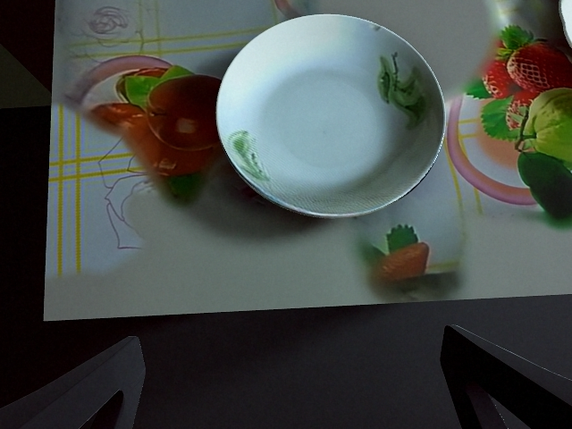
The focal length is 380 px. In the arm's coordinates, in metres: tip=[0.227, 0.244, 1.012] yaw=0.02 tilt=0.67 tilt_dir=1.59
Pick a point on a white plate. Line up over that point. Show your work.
White plate: at (351, 79)
Where the gripper would land: (286, 325)
Error right in the picture ≈ 0.056 m
Error up in the picture ≈ 0.192 m
Picture right, in the arm's axes = (cos(yaw), sin(yaw)) = (cos(0.02), sin(0.02)) = (1.000, 0.020)
Picture up, in the arm's axes = (-sin(yaw), cos(yaw)) = (-0.020, 1.000)
Move = error right · picture right + error up · picture up = 0.056 · (1.000, 0.020) + 0.192 · (-0.020, 1.000) = (0.052, 0.193) m
Target = tip + move = (0.227, 0.244) + (0.052, 0.193) = (0.279, 0.437) m
Distance to move = √(0.052² + 0.193²) = 0.200 m
Lined up before the move (within 0.02 m)? 0.200 ≥ 0.02, so no
